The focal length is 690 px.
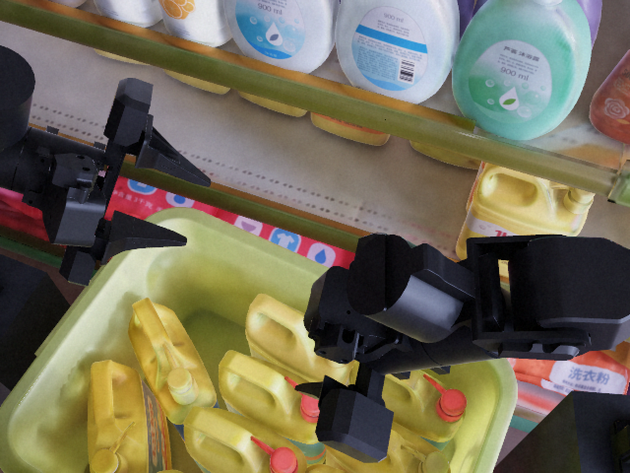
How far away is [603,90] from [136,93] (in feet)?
1.695

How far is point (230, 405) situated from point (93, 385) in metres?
0.170

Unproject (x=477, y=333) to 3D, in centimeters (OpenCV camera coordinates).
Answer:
(10.4, 6.2, 43.9)

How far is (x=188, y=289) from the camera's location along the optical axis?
40.58 inches

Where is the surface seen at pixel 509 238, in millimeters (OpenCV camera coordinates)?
(133, 2, 470)

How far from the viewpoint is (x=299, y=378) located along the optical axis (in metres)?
0.863

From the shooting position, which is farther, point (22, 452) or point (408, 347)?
point (22, 452)

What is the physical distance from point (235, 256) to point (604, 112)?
1.564 ft

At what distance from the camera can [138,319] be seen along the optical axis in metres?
0.876

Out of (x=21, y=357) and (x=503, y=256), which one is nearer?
(x=503, y=256)

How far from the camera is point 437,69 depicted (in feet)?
2.505

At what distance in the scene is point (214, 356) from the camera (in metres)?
1.065

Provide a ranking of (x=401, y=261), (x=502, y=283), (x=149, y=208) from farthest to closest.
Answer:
(x=149, y=208)
(x=502, y=283)
(x=401, y=261)

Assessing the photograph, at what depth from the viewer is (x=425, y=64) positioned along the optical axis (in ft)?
2.492

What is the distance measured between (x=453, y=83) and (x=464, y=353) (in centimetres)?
39.9

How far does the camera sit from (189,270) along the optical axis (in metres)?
0.985

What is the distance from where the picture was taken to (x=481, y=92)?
763mm
